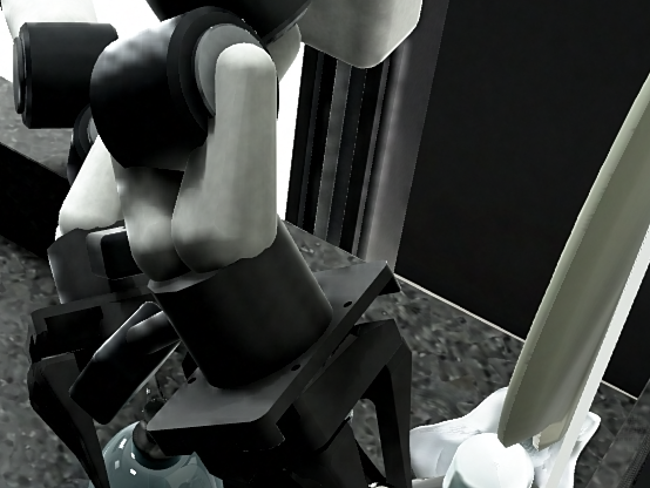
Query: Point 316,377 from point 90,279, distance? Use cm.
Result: 27.7 centimetres
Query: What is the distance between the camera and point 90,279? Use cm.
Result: 74.6 centimetres
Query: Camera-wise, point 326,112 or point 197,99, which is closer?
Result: Point 197,99
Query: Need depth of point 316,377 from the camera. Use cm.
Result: 50.1 centimetres
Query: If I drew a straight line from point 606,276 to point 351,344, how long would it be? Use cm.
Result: 11.7 centimetres
